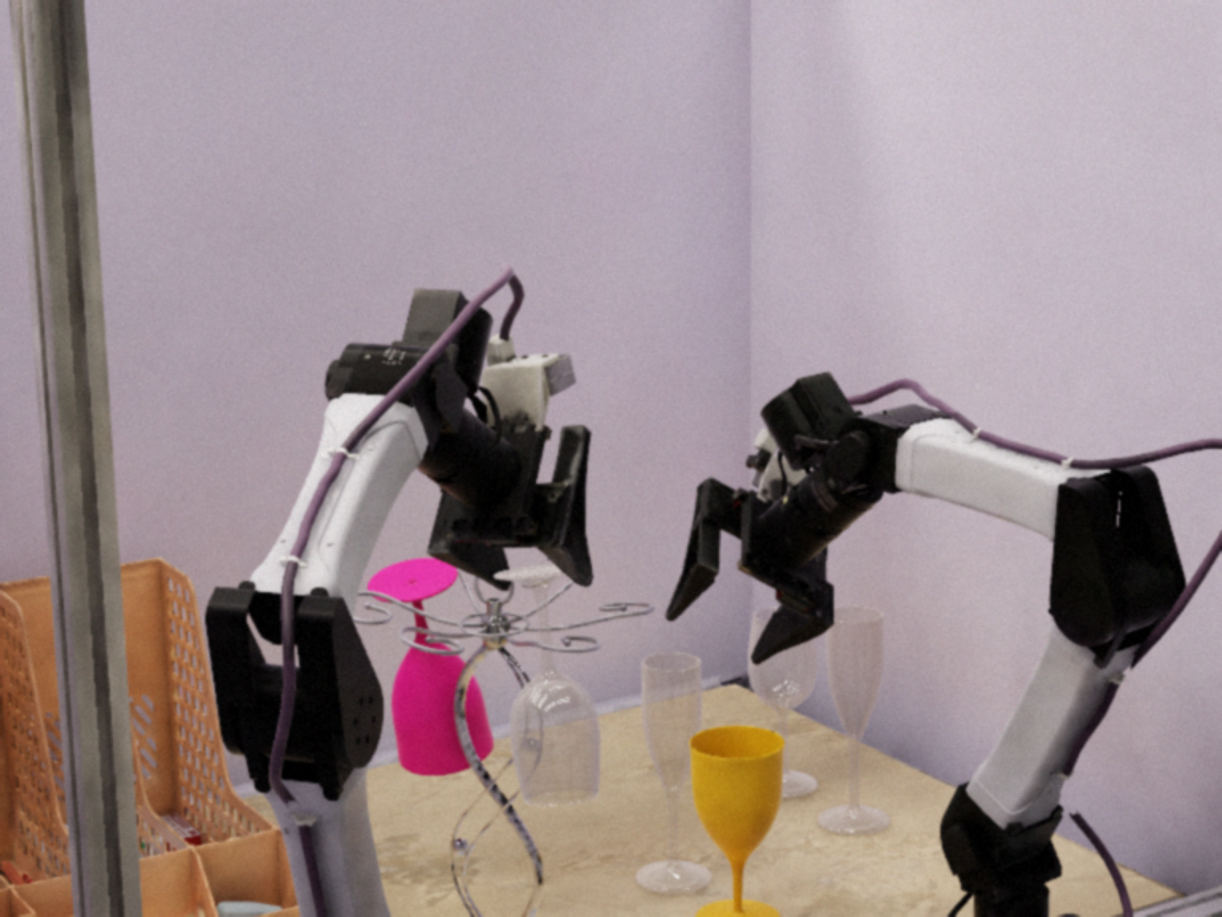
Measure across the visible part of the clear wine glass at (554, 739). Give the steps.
Physical size ~ 11.0 cm
Opposite edges: (554, 662), (554, 805)
Size in pixels = 805 - 662 = 143 px
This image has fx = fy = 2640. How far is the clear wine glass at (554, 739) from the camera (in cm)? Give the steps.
Distance from the camera = focal length * physical size / size in pixels = 2640 * 11.0 / 143 = 203.1 cm
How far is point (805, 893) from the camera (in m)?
2.397
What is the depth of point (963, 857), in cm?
216.2
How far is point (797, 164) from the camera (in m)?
2.801
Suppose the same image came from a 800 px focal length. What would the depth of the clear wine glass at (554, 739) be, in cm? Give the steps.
Distance from the camera = focal length * physical size / size in pixels = 800 * 11.0 / 143 = 61.5 cm
